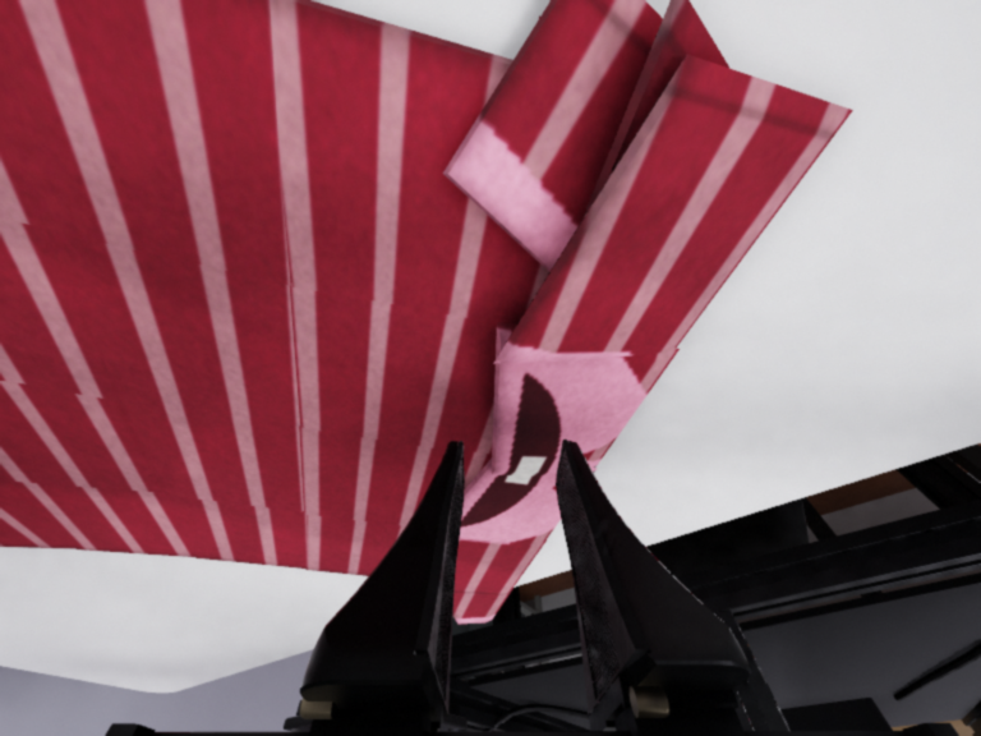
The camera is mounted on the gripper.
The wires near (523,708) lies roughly 448 millimeters from the fingertips.
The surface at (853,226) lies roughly 138 millimeters from the fingertips.
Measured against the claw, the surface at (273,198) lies left.
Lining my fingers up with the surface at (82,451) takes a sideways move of 197 millimeters to the left.
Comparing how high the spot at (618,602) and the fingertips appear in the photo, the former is lower.
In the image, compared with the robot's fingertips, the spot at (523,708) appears lower.
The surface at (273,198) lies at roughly 105 millimeters from the camera.
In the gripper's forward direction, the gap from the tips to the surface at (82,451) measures 23 millimeters.
